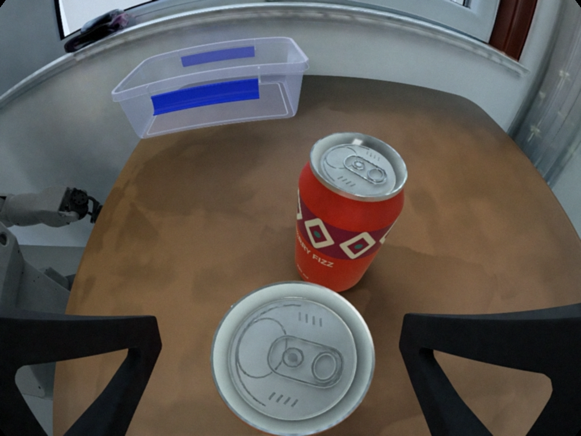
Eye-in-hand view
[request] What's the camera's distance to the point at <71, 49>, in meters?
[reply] 0.317 m
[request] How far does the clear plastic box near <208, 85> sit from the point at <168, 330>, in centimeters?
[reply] 29.5 cm
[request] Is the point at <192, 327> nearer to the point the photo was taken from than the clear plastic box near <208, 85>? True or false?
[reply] true
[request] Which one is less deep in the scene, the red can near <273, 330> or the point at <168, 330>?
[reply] the red can near <273, 330>
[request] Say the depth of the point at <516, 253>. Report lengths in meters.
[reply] 0.225 m
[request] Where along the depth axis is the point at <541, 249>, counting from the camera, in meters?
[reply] 0.226 m
